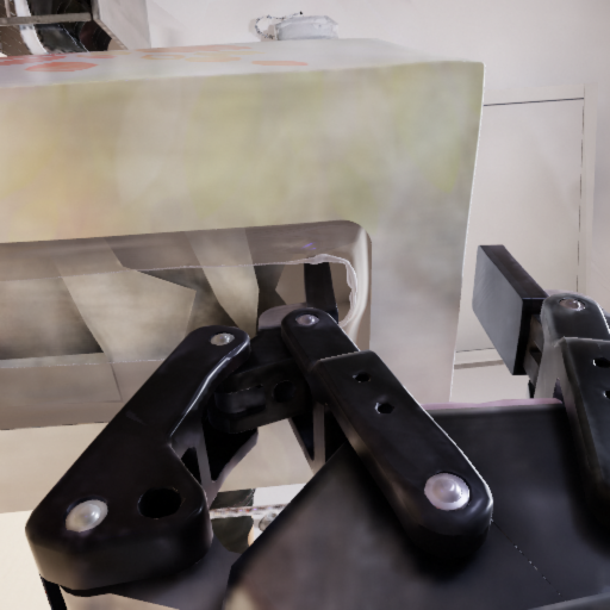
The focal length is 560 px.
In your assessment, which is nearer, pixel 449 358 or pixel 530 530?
pixel 530 530

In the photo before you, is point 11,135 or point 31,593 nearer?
point 11,135

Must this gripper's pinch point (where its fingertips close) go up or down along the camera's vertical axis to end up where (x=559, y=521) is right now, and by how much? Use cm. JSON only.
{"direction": "down", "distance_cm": 3.7}

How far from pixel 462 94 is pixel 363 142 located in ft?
0.078

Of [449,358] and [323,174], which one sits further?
[449,358]

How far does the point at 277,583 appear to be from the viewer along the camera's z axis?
6.8cm

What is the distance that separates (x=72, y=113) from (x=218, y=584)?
96 millimetres

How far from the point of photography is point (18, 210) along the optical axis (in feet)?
0.413

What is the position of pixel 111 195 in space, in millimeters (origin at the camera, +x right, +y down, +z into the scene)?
(-43, -24, 126)

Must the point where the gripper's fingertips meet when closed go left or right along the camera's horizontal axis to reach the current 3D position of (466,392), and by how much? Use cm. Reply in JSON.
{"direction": "right", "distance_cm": 56.4}

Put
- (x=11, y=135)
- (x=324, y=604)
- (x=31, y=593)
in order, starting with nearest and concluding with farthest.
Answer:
(x=324, y=604) → (x=11, y=135) → (x=31, y=593)

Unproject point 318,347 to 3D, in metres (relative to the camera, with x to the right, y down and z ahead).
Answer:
(0.003, 0.008, 0.111)

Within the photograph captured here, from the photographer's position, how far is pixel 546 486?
3.13 inches

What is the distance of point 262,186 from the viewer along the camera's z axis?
12.7cm

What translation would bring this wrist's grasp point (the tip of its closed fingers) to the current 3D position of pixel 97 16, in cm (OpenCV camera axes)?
(-49.9, -64.5, 110.0)

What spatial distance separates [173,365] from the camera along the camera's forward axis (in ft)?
0.354

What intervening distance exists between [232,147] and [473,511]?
0.089 metres

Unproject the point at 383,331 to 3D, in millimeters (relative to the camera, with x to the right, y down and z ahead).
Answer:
(21, 7, 149)

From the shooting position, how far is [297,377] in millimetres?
121

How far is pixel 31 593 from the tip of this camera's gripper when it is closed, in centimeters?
35.2

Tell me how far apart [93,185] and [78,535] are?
7.9 centimetres

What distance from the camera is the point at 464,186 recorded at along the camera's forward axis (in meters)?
0.134

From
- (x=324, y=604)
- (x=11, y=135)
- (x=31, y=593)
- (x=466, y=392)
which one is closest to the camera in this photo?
(x=324, y=604)

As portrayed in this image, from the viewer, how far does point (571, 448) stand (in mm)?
86

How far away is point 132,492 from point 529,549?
5.3 cm

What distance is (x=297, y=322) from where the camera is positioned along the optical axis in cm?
12.1

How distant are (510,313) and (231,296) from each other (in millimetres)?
69
